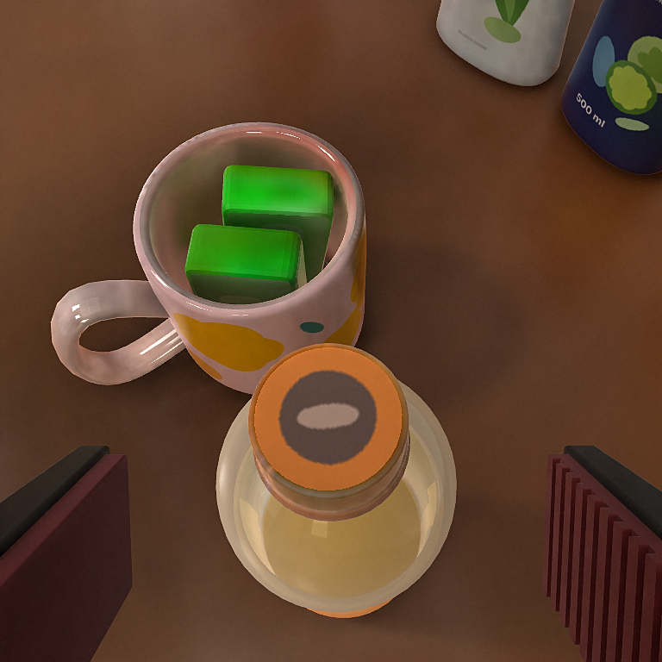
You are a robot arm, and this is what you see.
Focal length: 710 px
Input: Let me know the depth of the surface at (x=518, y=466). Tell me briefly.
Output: Maybe 13.6 inches.
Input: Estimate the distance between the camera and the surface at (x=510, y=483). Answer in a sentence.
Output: The depth is 13.5 inches.
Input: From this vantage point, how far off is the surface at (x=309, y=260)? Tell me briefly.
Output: Roughly 13.1 inches.
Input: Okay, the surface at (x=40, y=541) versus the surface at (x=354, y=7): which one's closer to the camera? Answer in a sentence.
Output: I'd say the surface at (x=40, y=541).
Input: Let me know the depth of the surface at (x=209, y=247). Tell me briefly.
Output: 11.2 inches.
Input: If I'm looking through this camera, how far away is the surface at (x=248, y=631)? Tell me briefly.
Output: Depth: 12.6 inches.
